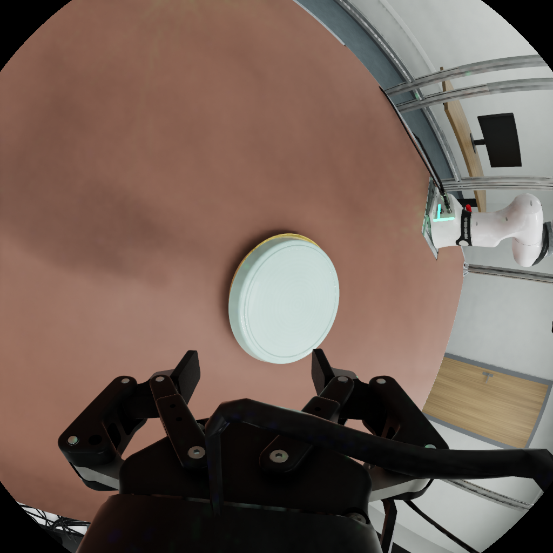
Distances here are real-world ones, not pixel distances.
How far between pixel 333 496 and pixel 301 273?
0.279 meters

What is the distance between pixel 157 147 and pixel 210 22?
0.260 meters

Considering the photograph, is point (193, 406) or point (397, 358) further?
point (397, 358)

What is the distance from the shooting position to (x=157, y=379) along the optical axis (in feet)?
0.329

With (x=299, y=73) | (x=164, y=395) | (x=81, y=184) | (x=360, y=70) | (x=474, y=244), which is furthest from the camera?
(x=474, y=244)

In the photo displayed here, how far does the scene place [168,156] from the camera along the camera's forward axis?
0.236m

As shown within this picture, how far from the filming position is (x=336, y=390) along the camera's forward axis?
0.096 meters

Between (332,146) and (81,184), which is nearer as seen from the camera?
(81,184)

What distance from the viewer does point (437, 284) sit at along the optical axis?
0.759 m

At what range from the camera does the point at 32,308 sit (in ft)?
0.532

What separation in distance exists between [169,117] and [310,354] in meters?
0.423

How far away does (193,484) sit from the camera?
0.157ft

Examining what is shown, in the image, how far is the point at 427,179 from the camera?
641mm

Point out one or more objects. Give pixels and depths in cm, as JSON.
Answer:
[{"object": "pale green plate", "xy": [295, 301], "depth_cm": 31.4}]

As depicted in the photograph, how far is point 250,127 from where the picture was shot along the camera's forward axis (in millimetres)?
289

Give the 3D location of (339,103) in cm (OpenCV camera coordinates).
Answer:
(12.7, -34.9, 38.0)

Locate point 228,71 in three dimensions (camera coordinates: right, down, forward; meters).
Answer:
(-0.071, -0.302, 0.252)

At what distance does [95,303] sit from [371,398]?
273mm
